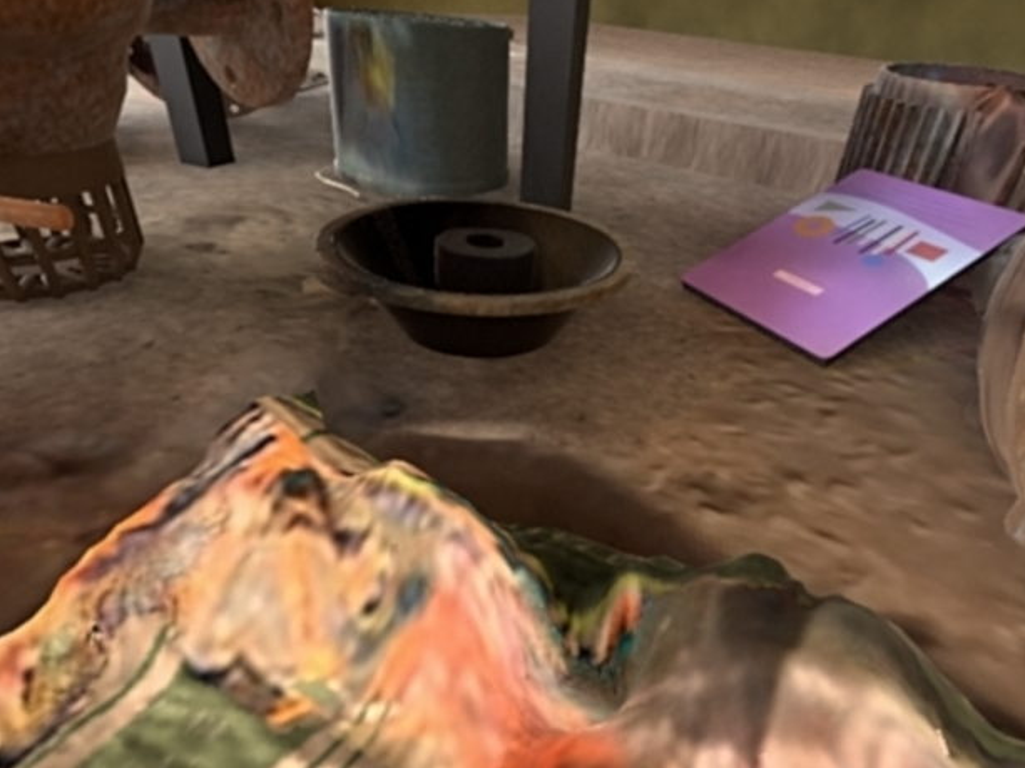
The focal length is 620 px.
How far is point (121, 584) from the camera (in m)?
0.23
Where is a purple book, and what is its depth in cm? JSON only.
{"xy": [828, 286], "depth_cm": 51.3}
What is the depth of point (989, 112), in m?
0.56
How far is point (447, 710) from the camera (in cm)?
21.1
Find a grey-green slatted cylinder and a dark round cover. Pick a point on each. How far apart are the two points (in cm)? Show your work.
Grey-green slatted cylinder: pixel (413, 121), depth ≈ 70.4 cm
Dark round cover: pixel (469, 260), depth ≈ 46.6 cm
Offset across the image ≈ 25.3 cm
Depth offset = 70.4 - 46.6 = 23.8 cm
Straight-line distance = √(offset across the image² + depth offset²) = √(25.3² + 23.8²) = 34.7 cm
